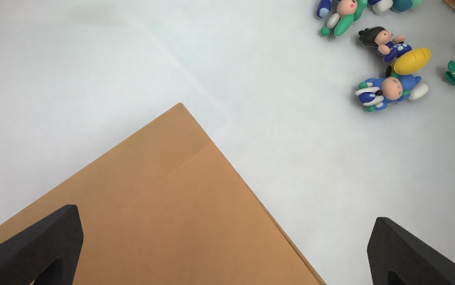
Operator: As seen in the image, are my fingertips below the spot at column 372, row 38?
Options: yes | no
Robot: yes
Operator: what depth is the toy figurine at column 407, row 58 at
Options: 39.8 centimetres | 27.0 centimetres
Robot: 39.8 centimetres
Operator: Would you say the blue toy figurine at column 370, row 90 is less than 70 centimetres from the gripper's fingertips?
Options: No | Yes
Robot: Yes
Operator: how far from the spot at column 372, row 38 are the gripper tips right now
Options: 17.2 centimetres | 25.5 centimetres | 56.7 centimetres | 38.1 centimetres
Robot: 38.1 centimetres
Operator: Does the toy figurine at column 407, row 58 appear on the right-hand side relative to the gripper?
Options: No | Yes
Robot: Yes
